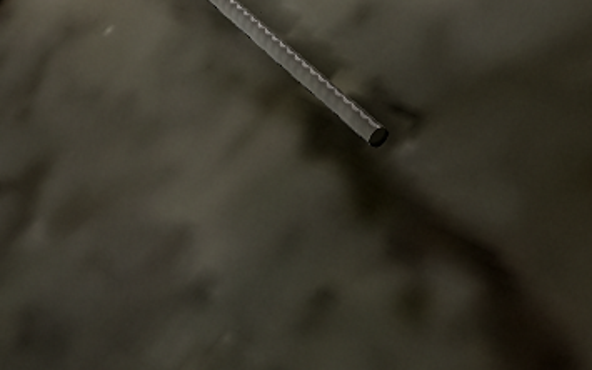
By my estimate, the point at (187, 290) is 66.9 cm from the camera.
distance from the thin ribbed rod at (359, 119) to the point at (57, 310) is roughly 18.9 cm
The distance between the lens and the thin ribbed rod at (359, 119) is 66.0 cm.
The camera sees the point at (57, 310) at a depth of 70.1 cm.
